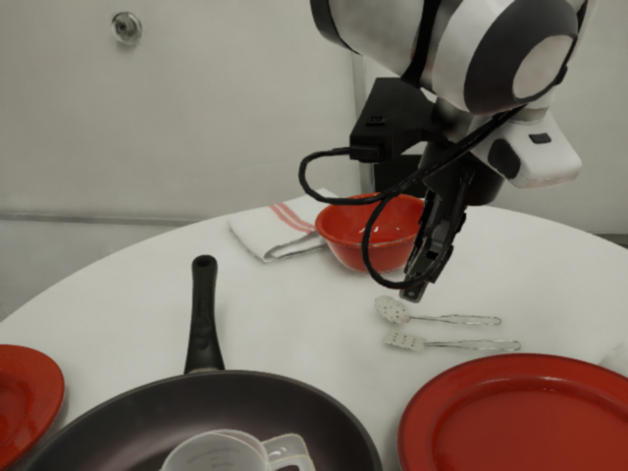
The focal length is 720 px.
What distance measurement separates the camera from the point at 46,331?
921 millimetres

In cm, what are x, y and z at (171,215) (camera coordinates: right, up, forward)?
(-31.4, 4.4, 157.8)

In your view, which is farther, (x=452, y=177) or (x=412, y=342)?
(x=412, y=342)

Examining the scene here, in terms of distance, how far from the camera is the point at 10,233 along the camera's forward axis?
1.680 metres

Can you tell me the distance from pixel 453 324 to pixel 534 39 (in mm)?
463

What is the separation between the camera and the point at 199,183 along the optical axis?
152.4 centimetres

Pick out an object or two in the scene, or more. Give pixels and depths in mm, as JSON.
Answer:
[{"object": "small steel skimmer", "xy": [394, 307], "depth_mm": 881}, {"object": "small slotted turner", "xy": [420, 345], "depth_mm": 815}]

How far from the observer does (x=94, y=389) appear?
0.803m

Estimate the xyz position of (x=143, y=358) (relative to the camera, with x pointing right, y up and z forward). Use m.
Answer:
(-0.201, -0.145, 0.846)

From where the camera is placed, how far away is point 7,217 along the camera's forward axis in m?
1.662

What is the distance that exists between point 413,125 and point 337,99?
2.621 feet

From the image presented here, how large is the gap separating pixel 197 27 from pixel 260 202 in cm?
37.3

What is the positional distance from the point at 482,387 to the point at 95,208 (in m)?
1.133

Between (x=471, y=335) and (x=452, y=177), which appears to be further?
(x=471, y=335)

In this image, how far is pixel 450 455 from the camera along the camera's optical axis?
0.654 metres

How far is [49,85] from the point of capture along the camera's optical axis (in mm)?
1501

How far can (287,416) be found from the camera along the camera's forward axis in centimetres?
69.2

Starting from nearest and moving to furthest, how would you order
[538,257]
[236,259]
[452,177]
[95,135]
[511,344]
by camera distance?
1. [452,177]
2. [511,344]
3. [538,257]
4. [236,259]
5. [95,135]
